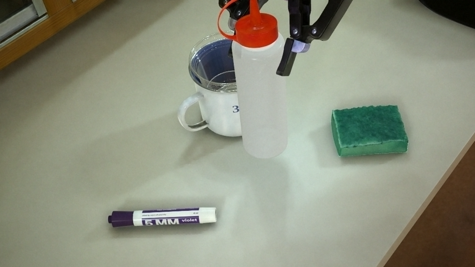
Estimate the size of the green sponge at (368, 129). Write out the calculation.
Physical size ≈ 8.6 cm
Edges: (332, 132), (404, 127)
Apparent size = √((404 − 332)² + (132 − 127)²) = 72 px
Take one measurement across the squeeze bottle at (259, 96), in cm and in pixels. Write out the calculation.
Physical size ≈ 5.1 cm
Edges: (238, 99), (286, 94)
Apparent size = √((286 − 238)² + (99 − 94)²) = 48 px
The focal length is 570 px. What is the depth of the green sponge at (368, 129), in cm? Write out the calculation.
Depth = focal length × physical size / apparent size = 570 × 8.6 / 72 = 68.1 cm
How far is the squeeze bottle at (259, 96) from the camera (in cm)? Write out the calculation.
Depth = focal length × physical size / apparent size = 570 × 5.1 / 48 = 60.6 cm
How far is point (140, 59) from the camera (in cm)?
83.8
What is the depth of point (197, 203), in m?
0.66
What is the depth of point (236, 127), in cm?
70.1
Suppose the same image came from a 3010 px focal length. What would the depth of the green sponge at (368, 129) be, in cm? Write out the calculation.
Depth = focal length × physical size / apparent size = 3010 × 8.6 / 72 = 359.5 cm
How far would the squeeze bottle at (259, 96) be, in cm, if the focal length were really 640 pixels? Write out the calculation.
Depth = focal length × physical size / apparent size = 640 × 5.1 / 48 = 68.0 cm
